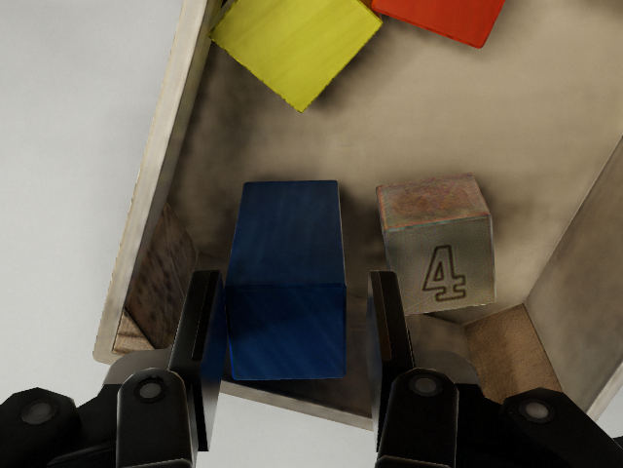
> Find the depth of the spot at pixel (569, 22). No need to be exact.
20 cm
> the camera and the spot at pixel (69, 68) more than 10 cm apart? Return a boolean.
true
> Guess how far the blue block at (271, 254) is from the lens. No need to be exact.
18 cm
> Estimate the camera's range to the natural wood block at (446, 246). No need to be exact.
20 cm
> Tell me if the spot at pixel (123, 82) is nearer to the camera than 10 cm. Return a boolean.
false
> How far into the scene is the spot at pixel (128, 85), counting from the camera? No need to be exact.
21 cm
